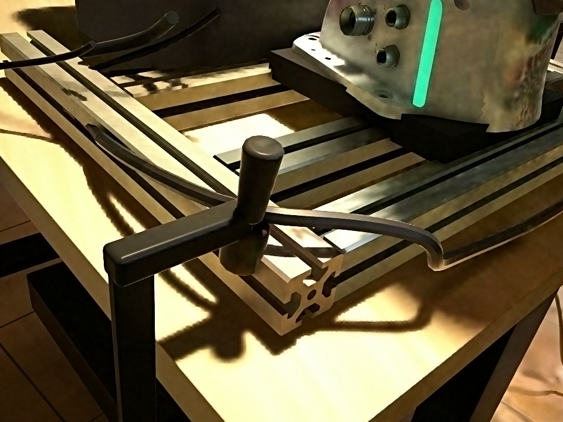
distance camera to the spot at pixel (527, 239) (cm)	40.4
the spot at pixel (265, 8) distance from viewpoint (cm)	50.3
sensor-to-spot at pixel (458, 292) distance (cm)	34.5
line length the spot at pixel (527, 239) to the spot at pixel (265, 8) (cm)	29.7
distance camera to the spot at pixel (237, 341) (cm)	29.2
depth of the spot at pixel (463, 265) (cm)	36.8
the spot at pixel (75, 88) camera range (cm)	42.6
